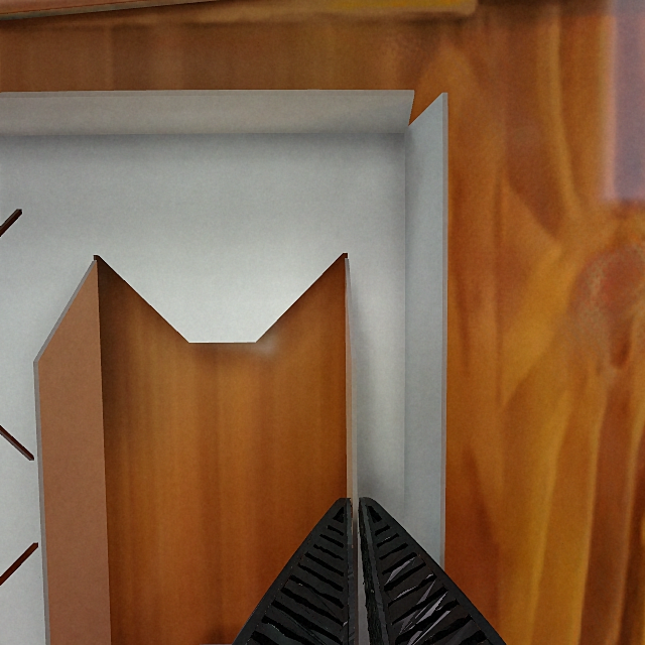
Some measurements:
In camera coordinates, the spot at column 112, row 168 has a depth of 13.0 centimetres.
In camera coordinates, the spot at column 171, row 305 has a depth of 13.3 centimetres.
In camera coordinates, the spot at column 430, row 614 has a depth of 8.2 centimetres.
